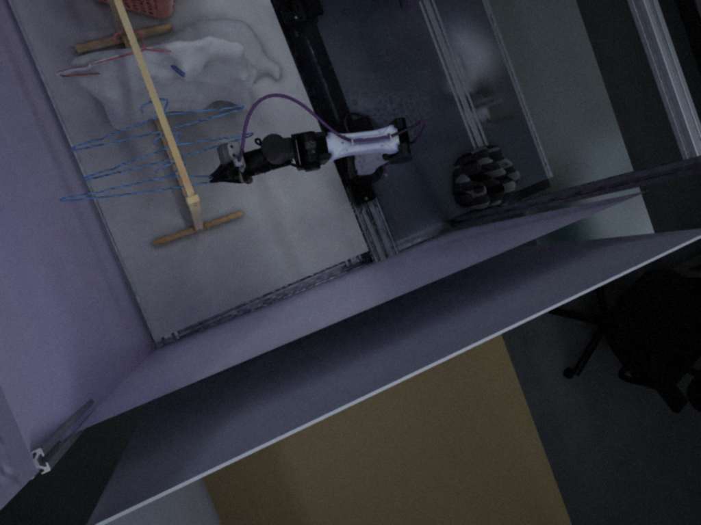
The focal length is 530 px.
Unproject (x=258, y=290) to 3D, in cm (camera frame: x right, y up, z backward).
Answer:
(-28.8, -8.9, -165.7)

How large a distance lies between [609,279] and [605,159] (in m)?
1.38

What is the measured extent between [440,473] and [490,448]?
0.656 ft

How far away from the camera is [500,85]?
1.89 metres

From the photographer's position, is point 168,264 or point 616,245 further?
point 168,264

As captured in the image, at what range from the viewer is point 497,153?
177.9 cm

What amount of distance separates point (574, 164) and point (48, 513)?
2511 millimetres

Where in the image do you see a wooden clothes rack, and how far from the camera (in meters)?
(163, 126), 1.026 meters

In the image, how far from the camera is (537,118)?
196.3 centimetres

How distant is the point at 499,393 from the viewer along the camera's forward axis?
1857 millimetres

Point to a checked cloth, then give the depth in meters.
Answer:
(478,182), 1.746 meters

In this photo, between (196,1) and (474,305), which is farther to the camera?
(196,1)

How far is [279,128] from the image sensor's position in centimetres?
168.9

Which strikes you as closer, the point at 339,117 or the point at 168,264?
the point at 168,264

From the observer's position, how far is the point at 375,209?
5.763ft

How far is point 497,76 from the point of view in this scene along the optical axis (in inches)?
74.33

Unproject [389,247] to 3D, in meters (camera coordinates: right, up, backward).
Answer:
(0.129, 0.051, -1.764)

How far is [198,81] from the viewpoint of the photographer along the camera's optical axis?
137.2 cm

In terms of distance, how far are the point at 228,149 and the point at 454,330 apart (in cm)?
61.6
